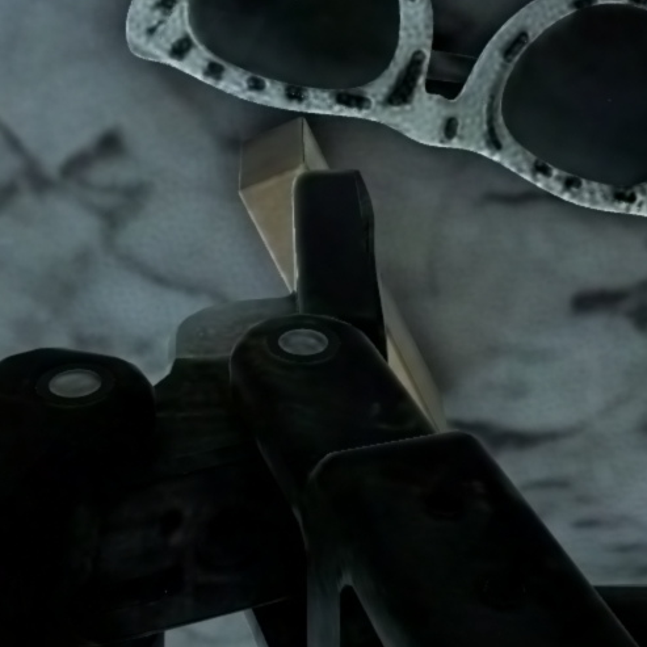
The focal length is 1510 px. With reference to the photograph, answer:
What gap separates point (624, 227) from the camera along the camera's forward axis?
0.323 m

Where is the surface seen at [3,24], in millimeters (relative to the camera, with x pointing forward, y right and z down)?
(297, -64, -60)

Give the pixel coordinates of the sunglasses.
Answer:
[568,146]

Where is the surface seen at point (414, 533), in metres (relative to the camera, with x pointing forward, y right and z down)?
(0.093, 0.005, 0.013)

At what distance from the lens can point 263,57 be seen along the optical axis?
0.281m

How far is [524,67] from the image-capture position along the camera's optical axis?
286 mm

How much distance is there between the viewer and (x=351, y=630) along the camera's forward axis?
102 millimetres

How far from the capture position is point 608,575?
0.370 m

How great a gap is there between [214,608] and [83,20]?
19.5 centimetres

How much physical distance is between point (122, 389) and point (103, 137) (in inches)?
7.87

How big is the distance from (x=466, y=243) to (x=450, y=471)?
228 mm

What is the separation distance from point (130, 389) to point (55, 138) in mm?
202

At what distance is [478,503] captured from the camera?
0.096m

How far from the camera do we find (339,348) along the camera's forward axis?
122 millimetres

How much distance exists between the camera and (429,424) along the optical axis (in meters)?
0.112
